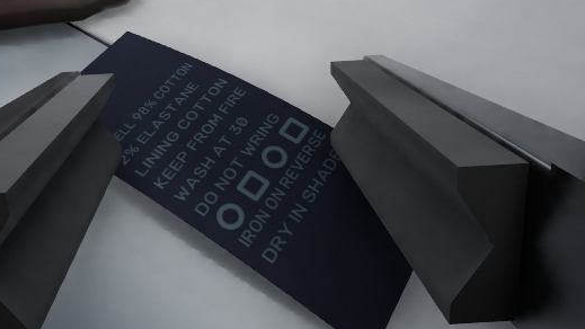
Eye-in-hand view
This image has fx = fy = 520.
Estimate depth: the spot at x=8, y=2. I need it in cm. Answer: 15.3
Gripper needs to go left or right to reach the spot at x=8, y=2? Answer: left
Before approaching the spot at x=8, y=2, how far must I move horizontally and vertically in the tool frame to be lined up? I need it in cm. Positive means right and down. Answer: [-6.3, -2.1]
